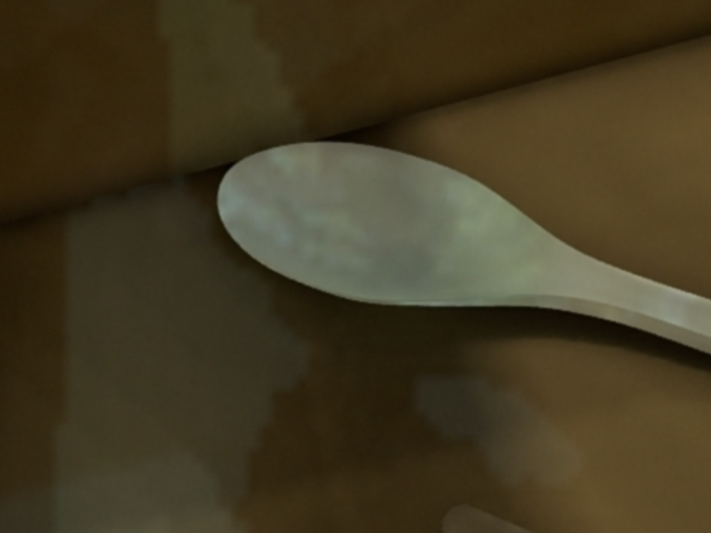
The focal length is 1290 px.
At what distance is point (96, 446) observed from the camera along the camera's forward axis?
0.187 metres

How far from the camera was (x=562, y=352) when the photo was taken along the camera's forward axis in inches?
7.20

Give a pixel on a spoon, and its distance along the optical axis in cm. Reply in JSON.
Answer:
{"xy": [391, 249], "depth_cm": 20.5}

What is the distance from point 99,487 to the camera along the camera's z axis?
0.594ft

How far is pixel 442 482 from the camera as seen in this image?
0.169 metres

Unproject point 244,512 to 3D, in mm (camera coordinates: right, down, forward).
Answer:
(-15, 33, 172)

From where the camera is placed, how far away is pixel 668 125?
21.8 cm

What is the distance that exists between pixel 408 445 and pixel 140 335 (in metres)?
0.052

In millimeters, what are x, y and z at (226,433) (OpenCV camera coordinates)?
(-19, 24, 184)

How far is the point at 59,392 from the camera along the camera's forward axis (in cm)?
19.8

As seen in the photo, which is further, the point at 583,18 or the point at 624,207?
the point at 583,18

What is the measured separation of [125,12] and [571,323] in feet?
0.300

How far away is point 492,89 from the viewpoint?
0.236m

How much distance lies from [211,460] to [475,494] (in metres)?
0.038

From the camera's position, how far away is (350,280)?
0.650ft

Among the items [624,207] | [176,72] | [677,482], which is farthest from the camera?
[176,72]

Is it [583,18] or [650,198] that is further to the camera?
[583,18]

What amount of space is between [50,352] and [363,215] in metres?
0.055
